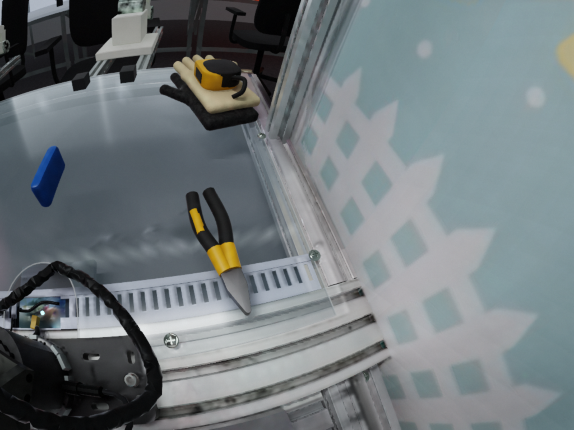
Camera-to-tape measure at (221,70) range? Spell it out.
twelve inches
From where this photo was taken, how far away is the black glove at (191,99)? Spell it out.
thirteen inches
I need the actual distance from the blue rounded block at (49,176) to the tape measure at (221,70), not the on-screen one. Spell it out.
eleven inches
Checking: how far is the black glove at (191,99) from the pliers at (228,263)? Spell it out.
eleven inches
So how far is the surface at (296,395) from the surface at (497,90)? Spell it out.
ten inches
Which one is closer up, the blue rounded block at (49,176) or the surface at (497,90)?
the surface at (497,90)
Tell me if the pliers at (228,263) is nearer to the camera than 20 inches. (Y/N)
Y
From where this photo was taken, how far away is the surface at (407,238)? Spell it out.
seven inches
